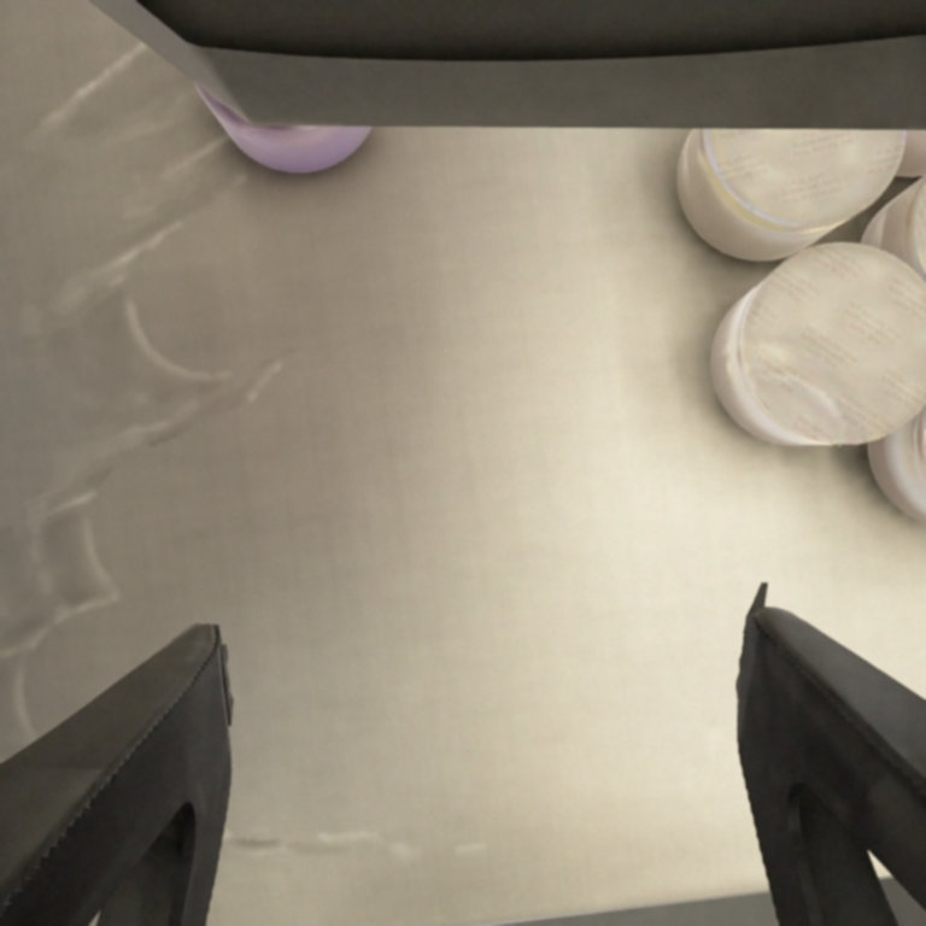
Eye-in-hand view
**From the fingertips, how would one move along the gripper's axes to arrive at the surface at <382, 891> (cm)?**
Left 3.3 cm, down 27.0 cm, forward 18.1 cm.

**distance from camera to the surface at <522, 134> (cm)?**
Around 40.6 cm.

**Is the surface at <522, 134> left or right of the robot hand?**
Right.

**Distance the end effector must still advance to draw even with the surface at <83, 602> (cm)?**
Around 23.8 cm.

**Which side would I find the surface at <83, 602> on relative to my fingers, left or right?**
Left.

